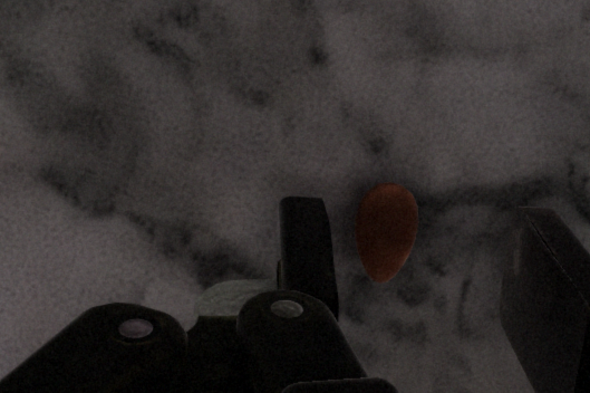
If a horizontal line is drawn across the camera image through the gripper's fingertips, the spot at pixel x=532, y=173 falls above it.
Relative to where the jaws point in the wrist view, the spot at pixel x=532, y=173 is 1 cm up.
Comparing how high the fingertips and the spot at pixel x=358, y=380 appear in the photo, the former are higher.
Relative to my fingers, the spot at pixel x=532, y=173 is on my right.
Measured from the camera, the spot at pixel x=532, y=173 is 18 cm away.
